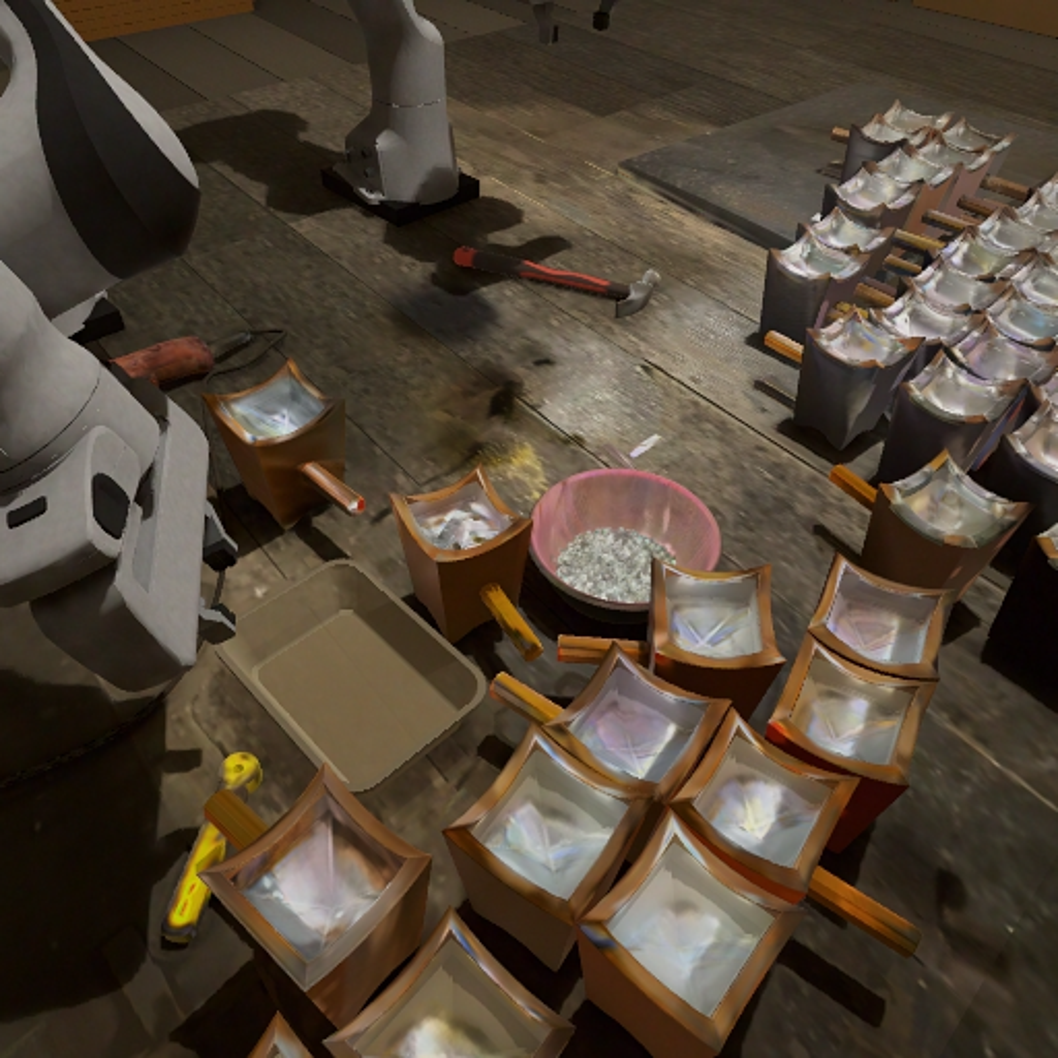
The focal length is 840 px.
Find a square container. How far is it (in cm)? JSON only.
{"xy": [341, 912], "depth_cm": 48.4}
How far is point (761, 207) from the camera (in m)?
1.32
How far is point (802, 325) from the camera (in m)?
1.03
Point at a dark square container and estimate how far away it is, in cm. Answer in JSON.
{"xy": [924, 410], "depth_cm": 81.2}
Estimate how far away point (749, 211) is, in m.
1.30
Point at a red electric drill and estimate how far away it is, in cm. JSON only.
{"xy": [184, 358], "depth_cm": 97.5}
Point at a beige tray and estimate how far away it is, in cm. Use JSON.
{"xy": [356, 707], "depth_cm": 68.1}
